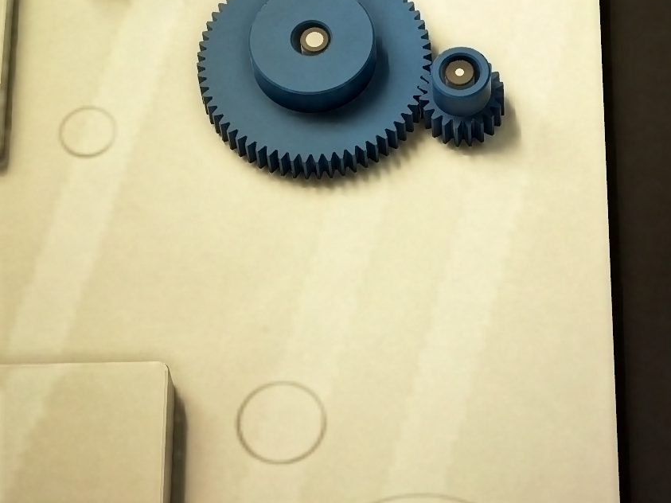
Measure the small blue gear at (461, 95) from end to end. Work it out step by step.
Actual size ~ 2.6 cm
Edges: (459, 46), (463, 139)
Size in pixels = sqrt((463 - 459)**2 + (139 - 46)**2) = 93 px
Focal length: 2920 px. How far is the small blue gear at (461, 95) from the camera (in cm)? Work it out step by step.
Depth = focal length * actual size / size in pixels = 2920 * 2.6 / 93 = 81.6 cm
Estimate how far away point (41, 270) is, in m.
0.760
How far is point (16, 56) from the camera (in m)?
0.792
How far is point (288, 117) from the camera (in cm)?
76.8
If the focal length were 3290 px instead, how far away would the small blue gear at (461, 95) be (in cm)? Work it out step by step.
Depth = focal length * actual size / size in pixels = 3290 * 2.6 / 93 = 92.0 cm
